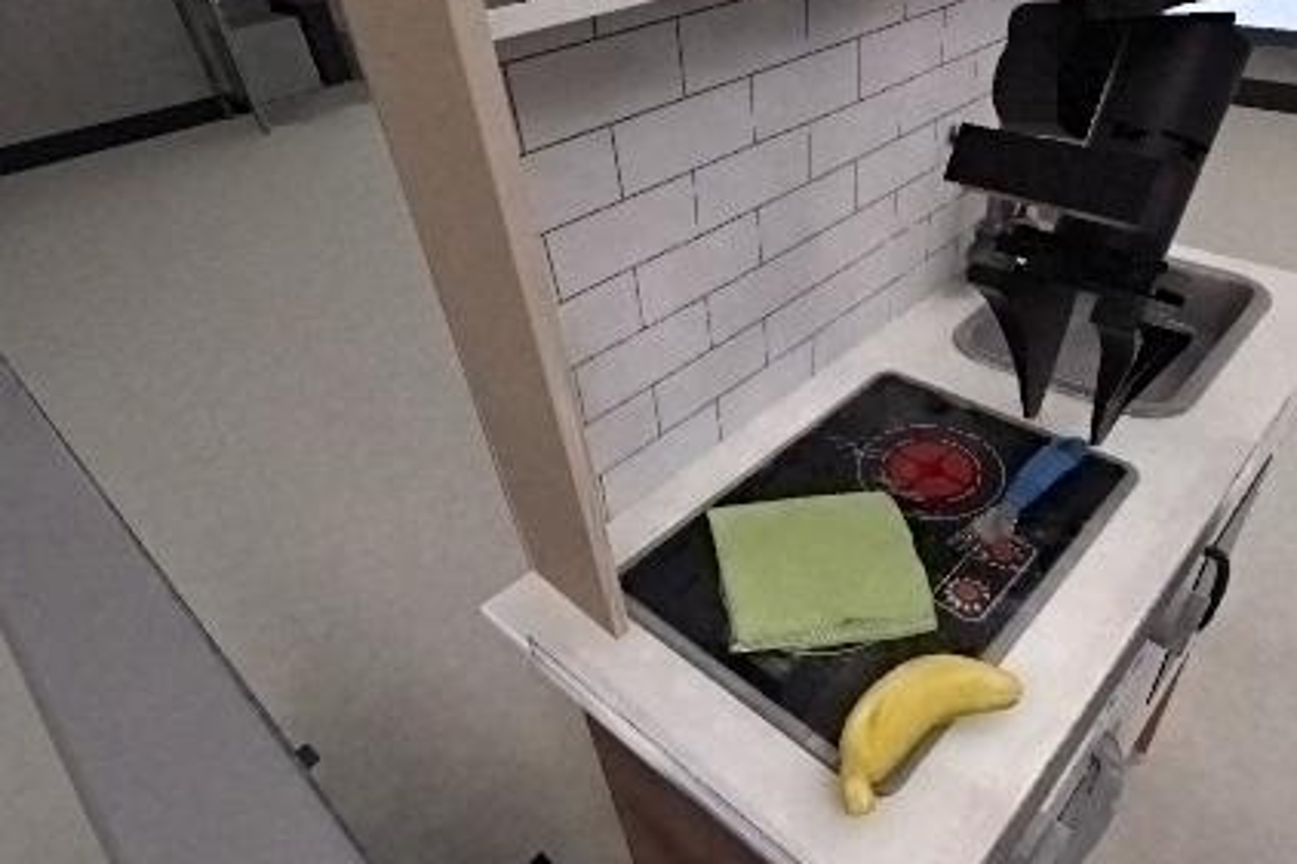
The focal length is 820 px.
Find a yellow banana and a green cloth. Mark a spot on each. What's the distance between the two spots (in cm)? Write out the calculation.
Yellow banana: pixel (902, 693), depth: about 35.4 cm
Green cloth: pixel (806, 576), depth: about 44.1 cm
Difference in the image plane: about 5.2 cm
Depth difference = 44.1 - 35.4 = 8.7 cm
Straight-line distance = sqrt(difference in the image plane^2 + depth difference^2) = sqrt(5.2^2 + 8.7^2) = 10.1 cm
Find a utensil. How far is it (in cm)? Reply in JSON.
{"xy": [1046, 471], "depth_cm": 48.0}
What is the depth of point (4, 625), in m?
0.178
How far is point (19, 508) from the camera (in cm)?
20.9
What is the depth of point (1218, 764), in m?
1.068
